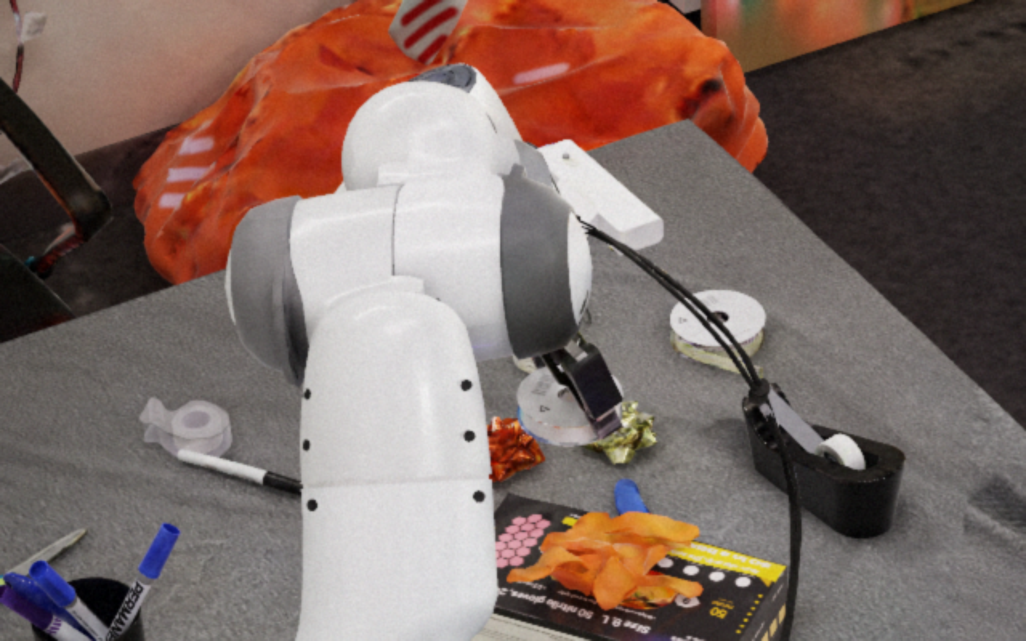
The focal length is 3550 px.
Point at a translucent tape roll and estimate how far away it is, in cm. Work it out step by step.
Position in the image: (173, 431)
Opposite edges: (144, 426), (230, 430)
Span in pixels = sqrt((230 - 144)**2 + (430 - 426)**2) = 86 px
Real span ~ 7.5 cm
Depth = focal length * real span / span in pixels = 3550 * 7.5 / 86 = 309.6 cm
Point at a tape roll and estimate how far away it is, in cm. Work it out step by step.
Position in the image: (829, 449)
Opposite edges: (821, 443), (862, 455)
Span in pixels = sqrt((862 - 821)**2 + (455 - 443)**2) = 43 px
Real span ~ 3.4 cm
Depth = focal length * real span / span in pixels = 3550 * 3.4 / 43 = 280.7 cm
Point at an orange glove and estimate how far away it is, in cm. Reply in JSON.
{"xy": [630, 537], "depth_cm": 275.1}
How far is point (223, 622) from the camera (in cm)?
280.8
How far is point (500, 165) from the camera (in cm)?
219.7
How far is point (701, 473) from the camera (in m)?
2.929
